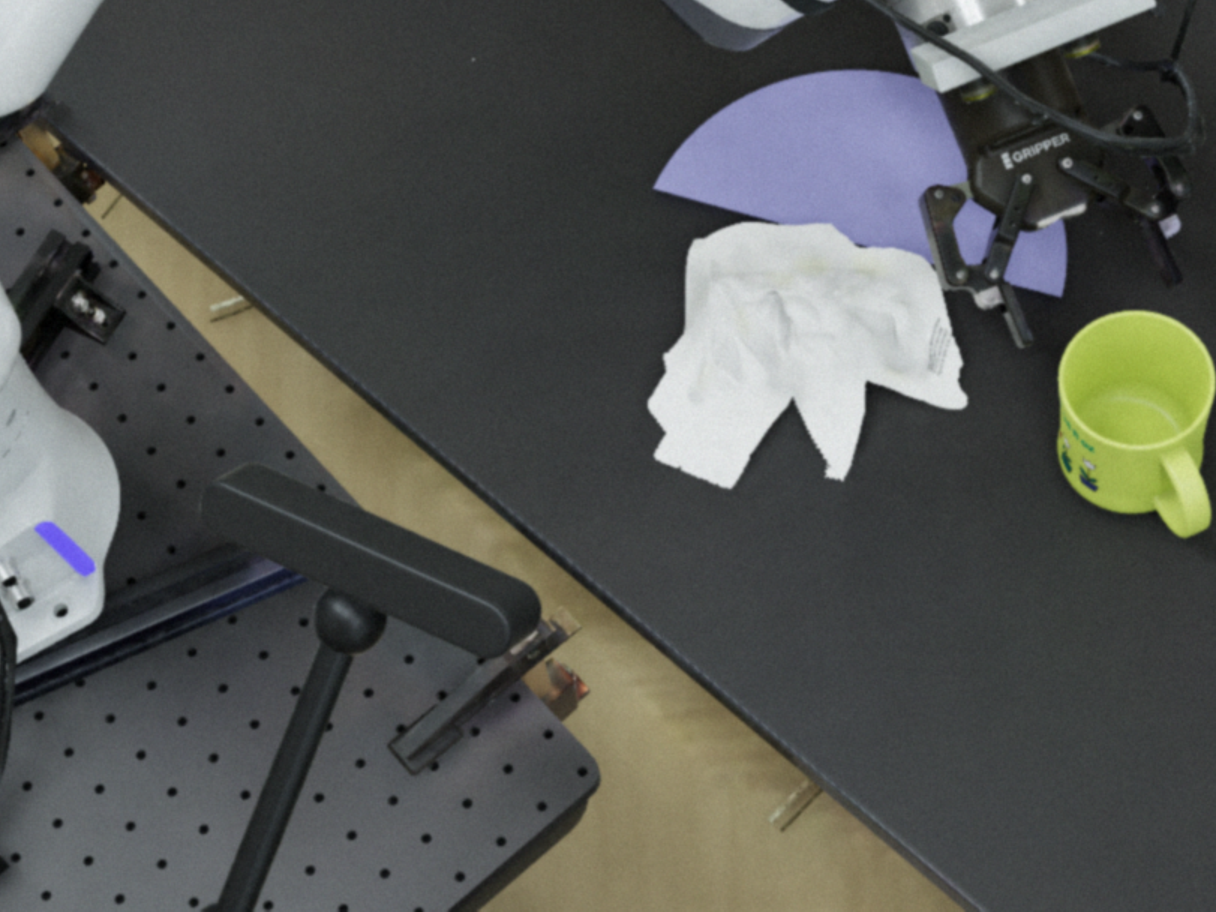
Operator: What gripper opening do I need for the yellow green mug in centimetres?
Robot: ~8 cm.
Operator: How long is the yellow green mug in reality in centimetres?
Robot: ~12 cm.
Operator: how far between the yellow green mug at pixel (1116,413) and the crumpled white sheet at pixel (772,309)
Report lengths in centimetres.
Robot: ~21 cm.
Operator: Looking at this photo, what's the depth of the crumpled white sheet in centimetres?
Robot: ~189 cm.
